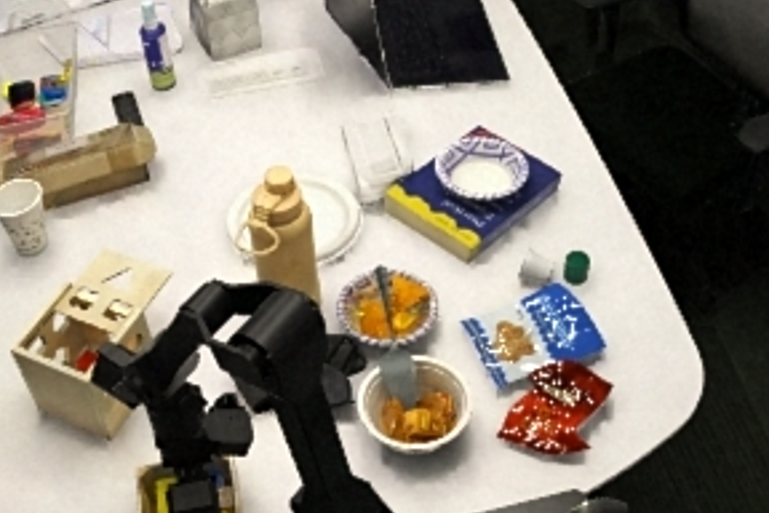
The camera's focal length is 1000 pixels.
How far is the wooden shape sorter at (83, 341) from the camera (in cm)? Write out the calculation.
Actual size ≈ 25.7 cm
Endpoints: (58, 418), (114, 251)
Apparent size = √((114 - 58)² + (418 - 251)²) = 176 px
Distance = focal length × actual size / apparent size = 1000 × 25.7 / 176 = 146.0 cm
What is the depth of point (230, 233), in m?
1.614
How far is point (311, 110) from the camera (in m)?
1.829
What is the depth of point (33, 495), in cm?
134.8
